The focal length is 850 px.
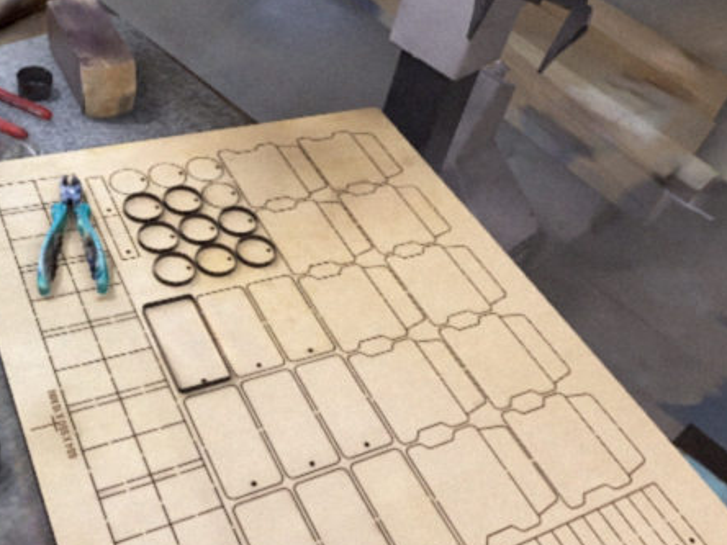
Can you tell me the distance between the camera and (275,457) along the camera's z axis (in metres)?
0.718

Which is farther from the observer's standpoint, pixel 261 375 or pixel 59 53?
pixel 59 53

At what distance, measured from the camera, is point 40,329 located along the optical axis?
74.3 cm

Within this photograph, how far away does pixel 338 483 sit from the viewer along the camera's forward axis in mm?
717

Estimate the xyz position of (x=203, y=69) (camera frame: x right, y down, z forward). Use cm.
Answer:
(-54.0, -68.7, 279.8)

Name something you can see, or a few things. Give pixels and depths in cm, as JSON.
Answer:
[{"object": "teal handled pliers", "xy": [81, 210], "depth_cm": 83.7}]

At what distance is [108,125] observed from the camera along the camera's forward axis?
0.996 metres

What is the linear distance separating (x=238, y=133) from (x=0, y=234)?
0.322m

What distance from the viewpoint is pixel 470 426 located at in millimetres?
793

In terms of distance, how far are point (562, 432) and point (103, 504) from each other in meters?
0.418

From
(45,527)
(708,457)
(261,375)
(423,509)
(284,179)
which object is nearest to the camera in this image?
(45,527)

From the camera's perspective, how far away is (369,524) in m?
0.699

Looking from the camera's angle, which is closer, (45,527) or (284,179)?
(45,527)

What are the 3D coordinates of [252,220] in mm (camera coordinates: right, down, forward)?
(-121, -57, 914)

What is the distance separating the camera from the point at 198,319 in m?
0.799

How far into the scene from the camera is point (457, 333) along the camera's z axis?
87.1 centimetres

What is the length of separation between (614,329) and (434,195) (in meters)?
1.505

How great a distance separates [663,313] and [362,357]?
6.113 ft
